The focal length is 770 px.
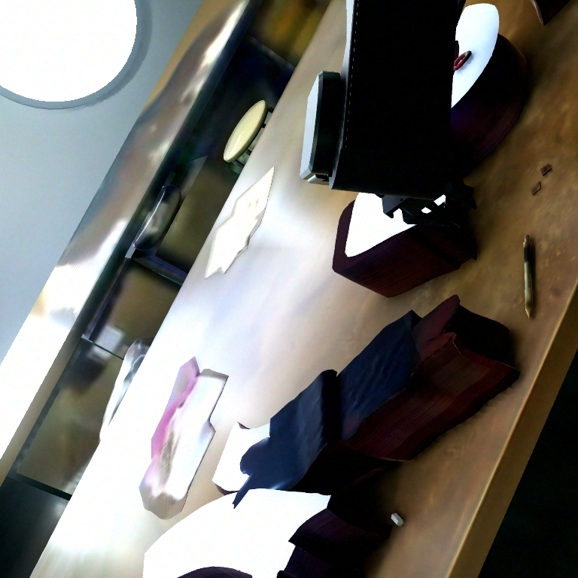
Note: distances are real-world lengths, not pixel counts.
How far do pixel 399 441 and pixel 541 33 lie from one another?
74.1cm

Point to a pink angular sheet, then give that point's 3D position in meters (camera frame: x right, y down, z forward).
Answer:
(192, 369), at (-0.236, 0.198, 1.881)

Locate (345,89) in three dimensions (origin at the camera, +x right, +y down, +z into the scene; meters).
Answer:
(0.043, -0.149, 0.577)

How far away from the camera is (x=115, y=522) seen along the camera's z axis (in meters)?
1.82

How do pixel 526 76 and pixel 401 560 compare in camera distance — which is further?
pixel 526 76

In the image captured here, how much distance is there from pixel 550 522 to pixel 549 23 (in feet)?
3.58

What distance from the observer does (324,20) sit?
2.40 meters

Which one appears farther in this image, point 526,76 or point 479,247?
point 526,76

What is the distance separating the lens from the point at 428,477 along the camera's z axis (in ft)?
3.24

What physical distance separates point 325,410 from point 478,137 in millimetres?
511

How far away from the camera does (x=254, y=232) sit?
199.0 cm

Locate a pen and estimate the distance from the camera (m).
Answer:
[527, 244], 1.034 m

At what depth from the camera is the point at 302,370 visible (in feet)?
4.62

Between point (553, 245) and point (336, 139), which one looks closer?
point (336, 139)

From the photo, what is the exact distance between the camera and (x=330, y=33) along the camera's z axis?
228.2cm

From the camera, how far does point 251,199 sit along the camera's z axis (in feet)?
7.02

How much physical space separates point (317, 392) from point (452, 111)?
489 mm

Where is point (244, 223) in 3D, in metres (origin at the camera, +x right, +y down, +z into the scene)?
(-0.120, -0.179, 2.088)

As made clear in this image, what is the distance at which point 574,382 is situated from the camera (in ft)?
6.19
